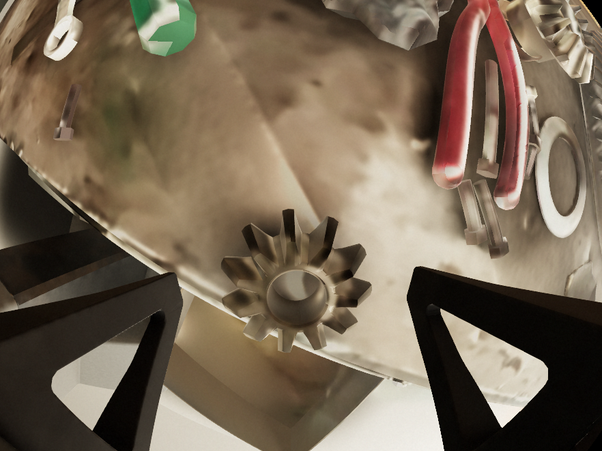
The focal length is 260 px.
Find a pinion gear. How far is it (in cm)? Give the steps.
Position in the image: (287, 321)
Endpoints: (271, 332), (321, 221)
Apparent span = √((321 − 271)² + (332 − 221)²) = 122 px
True span ≈ 4.5 cm
Distance = focal length × true span ÷ apparent span = 260 × 4.5 ÷ 122 = 9.6 cm
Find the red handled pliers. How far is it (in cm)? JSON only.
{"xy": [458, 107], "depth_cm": 8.5}
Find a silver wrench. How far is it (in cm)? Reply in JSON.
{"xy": [63, 50], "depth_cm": 8.4}
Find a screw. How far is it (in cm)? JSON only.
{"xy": [490, 213], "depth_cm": 9.8}
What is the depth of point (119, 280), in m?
0.45
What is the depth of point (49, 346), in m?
0.03
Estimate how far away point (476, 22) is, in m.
0.08
